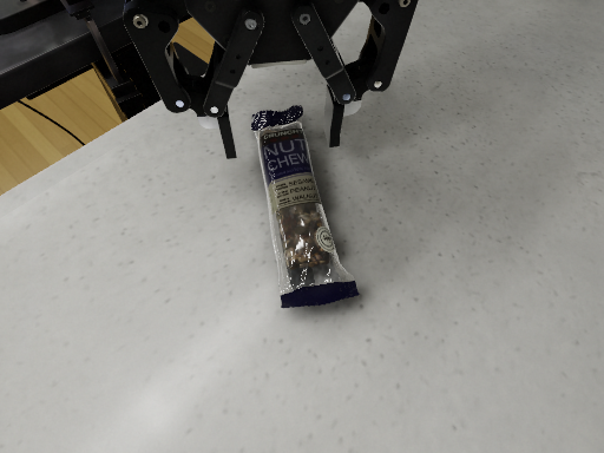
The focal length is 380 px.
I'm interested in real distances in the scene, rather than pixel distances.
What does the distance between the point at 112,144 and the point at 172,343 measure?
169 millimetres

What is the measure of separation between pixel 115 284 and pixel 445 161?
243mm

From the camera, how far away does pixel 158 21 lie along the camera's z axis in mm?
176

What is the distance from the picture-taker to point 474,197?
270 millimetres

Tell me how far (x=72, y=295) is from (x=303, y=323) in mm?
141

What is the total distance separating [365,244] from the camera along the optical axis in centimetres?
25.1

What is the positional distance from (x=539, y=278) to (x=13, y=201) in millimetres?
354

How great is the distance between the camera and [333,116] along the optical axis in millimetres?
242

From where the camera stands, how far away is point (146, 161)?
0.289m

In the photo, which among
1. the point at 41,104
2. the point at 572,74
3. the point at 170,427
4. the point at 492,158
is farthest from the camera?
the point at 41,104

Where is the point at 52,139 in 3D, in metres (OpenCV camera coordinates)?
(-0.944, -0.328, 1.456)

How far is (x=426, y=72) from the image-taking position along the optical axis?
1.122 ft

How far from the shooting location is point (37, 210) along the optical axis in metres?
0.266

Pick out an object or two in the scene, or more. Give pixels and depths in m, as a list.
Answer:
- granola bar (291,192): 0.248 m

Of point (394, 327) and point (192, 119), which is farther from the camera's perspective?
point (192, 119)

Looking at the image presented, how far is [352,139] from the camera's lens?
0.983 feet

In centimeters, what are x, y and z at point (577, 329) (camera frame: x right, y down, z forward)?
(15.8, 5.9, 22.1)

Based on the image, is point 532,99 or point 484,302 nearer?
point 484,302
